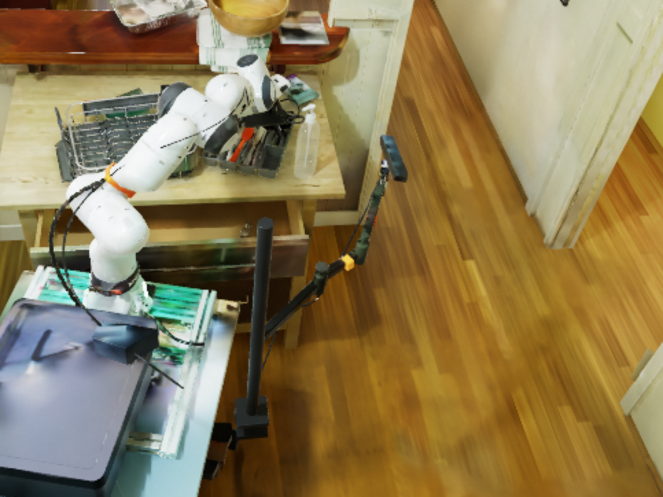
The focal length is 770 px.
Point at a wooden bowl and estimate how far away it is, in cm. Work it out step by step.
Location: (257, 15)
Edges: (210, 6), (288, 6)
Size in the image = 288 - 210 = 78 px
True size: about 28.5 cm
Depth = focal length * true size / size in the image = 770 * 28.5 / 78 = 281.3 cm
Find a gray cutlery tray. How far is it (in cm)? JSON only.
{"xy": [276, 154], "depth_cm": 253.3}
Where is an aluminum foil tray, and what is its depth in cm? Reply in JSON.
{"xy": [192, 3], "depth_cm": 278.7}
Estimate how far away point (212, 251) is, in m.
2.346
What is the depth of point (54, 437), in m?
1.653
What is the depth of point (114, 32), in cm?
265.1
